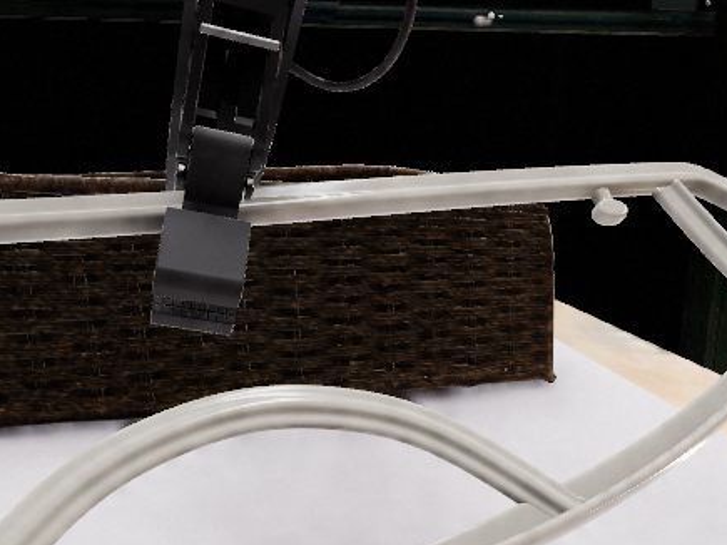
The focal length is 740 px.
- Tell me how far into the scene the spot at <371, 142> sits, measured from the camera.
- The camera's distance to the spot at <371, 142> comes out to 1.48 meters.
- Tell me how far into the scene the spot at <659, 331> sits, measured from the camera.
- The camera's distance to the spot at <659, 331> comes out to 1.66 meters.
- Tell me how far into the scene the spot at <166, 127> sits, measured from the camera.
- The camera's distance to the spot at <166, 127> comes out to 1.57 meters.
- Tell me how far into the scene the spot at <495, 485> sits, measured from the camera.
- The camera's distance to the spot at <495, 485> comes out to 0.15 meters.
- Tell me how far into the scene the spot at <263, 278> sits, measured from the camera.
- The camera's distance to the spot at <263, 278> comes out to 0.37 meters.
